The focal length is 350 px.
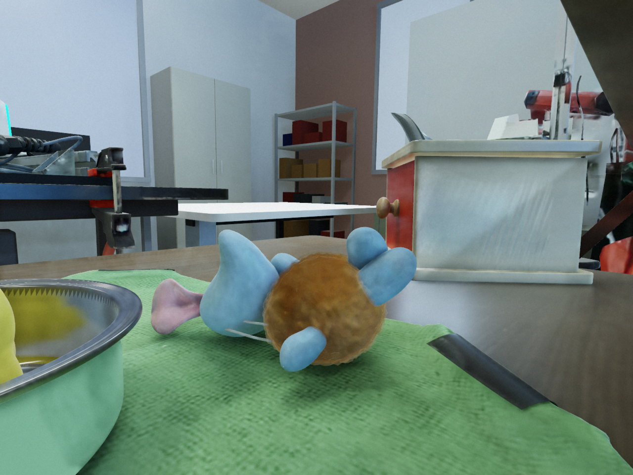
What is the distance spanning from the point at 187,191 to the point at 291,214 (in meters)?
0.482

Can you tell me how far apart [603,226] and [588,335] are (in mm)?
221

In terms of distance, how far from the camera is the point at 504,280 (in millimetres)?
280

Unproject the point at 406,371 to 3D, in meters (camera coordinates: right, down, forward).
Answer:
(0.033, 0.049, 0.128)

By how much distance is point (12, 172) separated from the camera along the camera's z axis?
0.519m

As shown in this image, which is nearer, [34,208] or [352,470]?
[352,470]

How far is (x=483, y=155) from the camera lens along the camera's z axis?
29.1 cm

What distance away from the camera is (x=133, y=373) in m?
0.122

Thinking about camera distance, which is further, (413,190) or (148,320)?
(413,190)

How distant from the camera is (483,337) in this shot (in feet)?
0.558

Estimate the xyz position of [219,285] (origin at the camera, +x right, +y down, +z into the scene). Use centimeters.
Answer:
(-3.7, 1.8, 13.3)

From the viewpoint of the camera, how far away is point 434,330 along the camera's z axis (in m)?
0.153

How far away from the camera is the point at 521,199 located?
0.280 m

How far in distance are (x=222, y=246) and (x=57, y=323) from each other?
6.2cm

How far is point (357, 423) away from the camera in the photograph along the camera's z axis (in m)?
0.097

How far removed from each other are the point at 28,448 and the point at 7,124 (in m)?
0.761

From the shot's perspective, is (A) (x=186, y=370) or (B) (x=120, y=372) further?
(A) (x=186, y=370)
